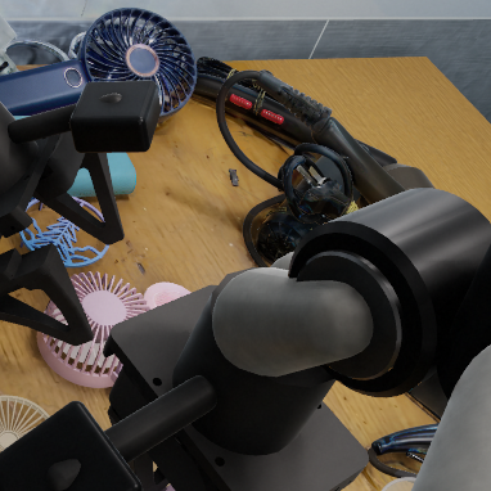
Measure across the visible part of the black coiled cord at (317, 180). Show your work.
True span ≈ 5.0 cm
Opposite edges: (285, 194), (348, 169)
Span in the image = √((348 - 285)² + (194 - 169)²) = 68 px
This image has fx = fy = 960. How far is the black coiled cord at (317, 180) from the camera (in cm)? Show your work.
Depth = focal length × true span / span in the image = 960 × 5.0 / 68 = 70.6 cm
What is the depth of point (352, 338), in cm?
28.5
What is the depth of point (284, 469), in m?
0.370
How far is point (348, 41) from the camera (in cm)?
108.6
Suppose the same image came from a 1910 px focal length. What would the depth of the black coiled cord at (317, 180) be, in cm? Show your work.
Depth = focal length × true span / span in the image = 1910 × 5.0 / 68 = 140.4 cm
